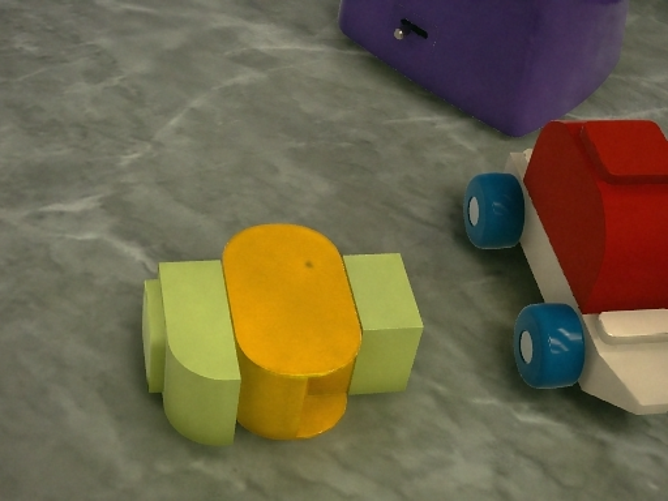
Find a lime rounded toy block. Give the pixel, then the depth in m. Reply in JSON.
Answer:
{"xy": [213, 379], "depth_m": 0.323}

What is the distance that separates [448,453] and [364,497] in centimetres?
3.2

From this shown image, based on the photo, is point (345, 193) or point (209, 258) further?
point (345, 193)

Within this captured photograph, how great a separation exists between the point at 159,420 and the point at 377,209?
12.7cm

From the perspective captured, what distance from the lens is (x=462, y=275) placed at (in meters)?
0.412

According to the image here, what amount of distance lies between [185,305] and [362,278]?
0.057 meters

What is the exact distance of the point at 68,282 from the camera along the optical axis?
15.12 inches

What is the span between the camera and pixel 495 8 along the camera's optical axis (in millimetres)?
449

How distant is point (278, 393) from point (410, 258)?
0.329 ft

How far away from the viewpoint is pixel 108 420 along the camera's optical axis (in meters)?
0.347

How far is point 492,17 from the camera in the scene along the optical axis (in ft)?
1.481

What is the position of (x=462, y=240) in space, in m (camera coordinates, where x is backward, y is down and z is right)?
(-0.425, -0.004, 0.048)

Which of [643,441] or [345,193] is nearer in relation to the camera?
[643,441]

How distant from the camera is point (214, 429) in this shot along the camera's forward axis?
0.339 m

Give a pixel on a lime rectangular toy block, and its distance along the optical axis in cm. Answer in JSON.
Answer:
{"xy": [393, 338], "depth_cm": 34.9}

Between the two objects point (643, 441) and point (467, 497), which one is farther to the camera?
point (643, 441)

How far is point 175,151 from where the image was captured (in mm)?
439

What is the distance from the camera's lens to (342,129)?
0.462m

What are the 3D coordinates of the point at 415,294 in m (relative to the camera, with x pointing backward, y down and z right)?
(-0.402, 0.015, 0.029)
